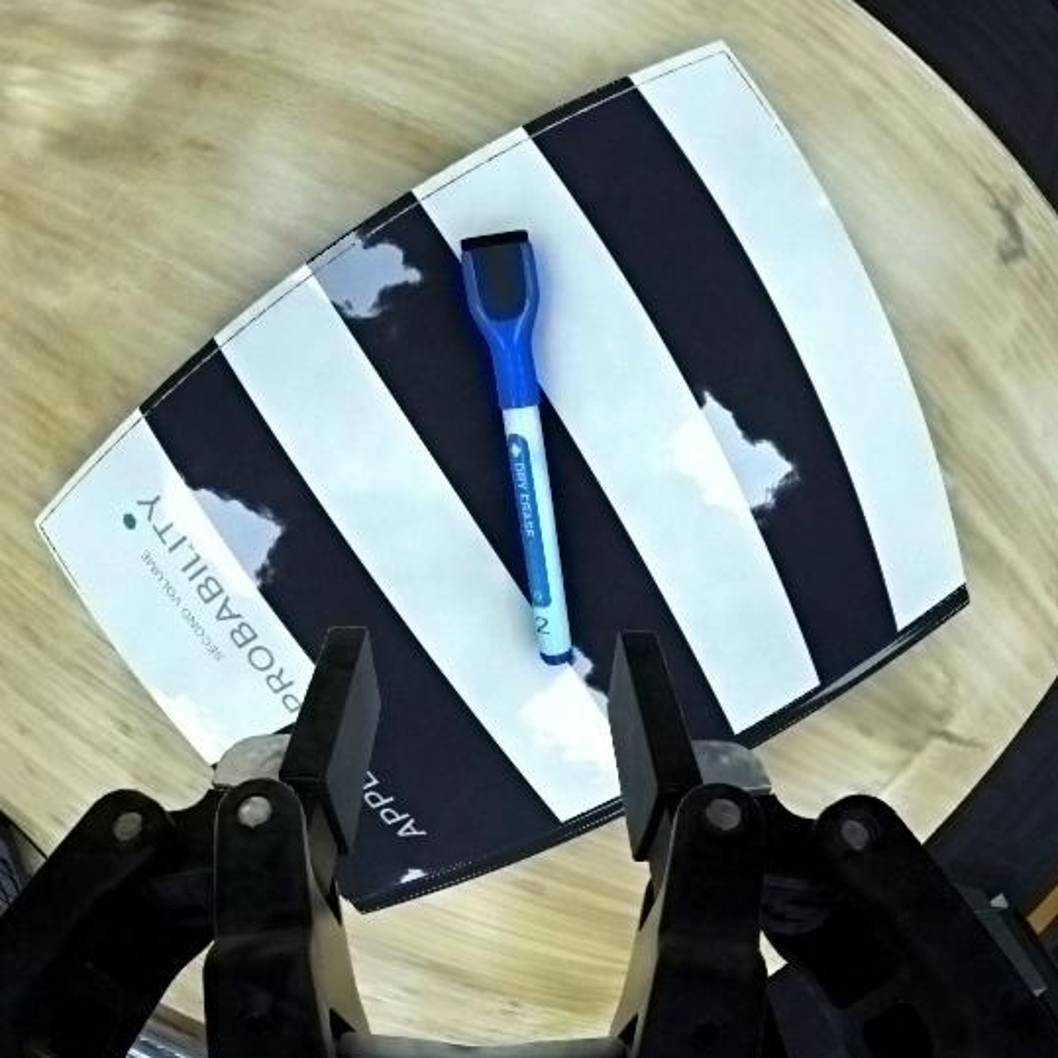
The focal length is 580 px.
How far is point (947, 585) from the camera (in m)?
0.168
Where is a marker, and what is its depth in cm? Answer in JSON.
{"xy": [515, 423], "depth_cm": 14.6}
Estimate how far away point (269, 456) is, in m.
0.160
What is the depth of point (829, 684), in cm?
18.2
